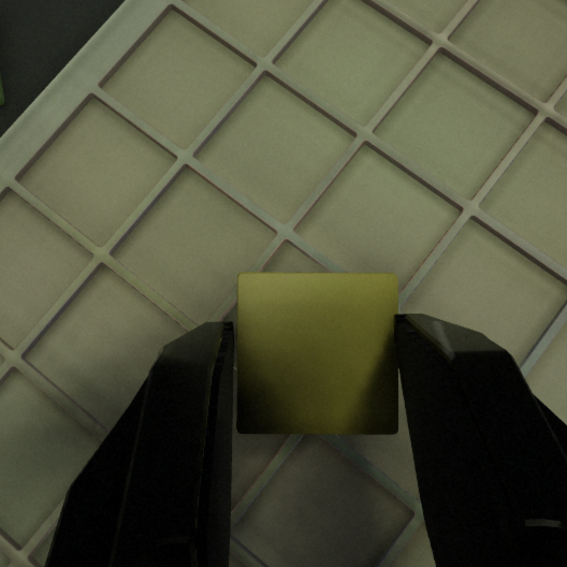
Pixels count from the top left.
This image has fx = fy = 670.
> Looking at this photo, what's the depth of the surface at (492, 177)?
Approx. 154 mm
> Check the photo: how much farther is the surface at (273, 208) than the surface at (519, 388)?
Approx. 82 mm
> What's the camera depth reading for the surface at (565, 367)?
Approx. 147 mm
> distance the surface at (273, 208) and the surface at (316, 199)
Approx. 10 mm
> The surface at (12, 357) or the surface at (432, 355), which one's closer?
The surface at (432, 355)
> I'm wondering how far the surface at (565, 367) is from the surface at (432, 355).
Approx. 76 mm
> Is the surface at (316, 199) less than 300 mm away from where the picture was taken? Write 1 for yes and 0 for no.
1
